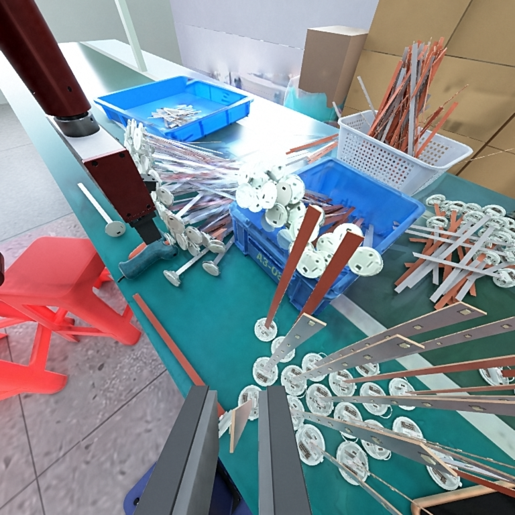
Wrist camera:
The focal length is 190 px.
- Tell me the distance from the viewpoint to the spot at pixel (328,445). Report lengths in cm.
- 27.4 centimetres
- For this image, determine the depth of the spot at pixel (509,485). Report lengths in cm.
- 24.9 centimetres
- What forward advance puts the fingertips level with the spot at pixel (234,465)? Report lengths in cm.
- 14.6 centimetres
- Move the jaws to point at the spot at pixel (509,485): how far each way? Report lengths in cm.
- Right by 33.3 centimetres; down by 26.0 centimetres
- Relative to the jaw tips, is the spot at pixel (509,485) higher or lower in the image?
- Lower
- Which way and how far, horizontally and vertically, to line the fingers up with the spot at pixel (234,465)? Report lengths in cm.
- Left by 2.4 centimetres; down by 24.8 centimetres
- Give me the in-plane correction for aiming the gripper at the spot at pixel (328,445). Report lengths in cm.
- Right by 10.9 centimetres; down by 23.8 centimetres
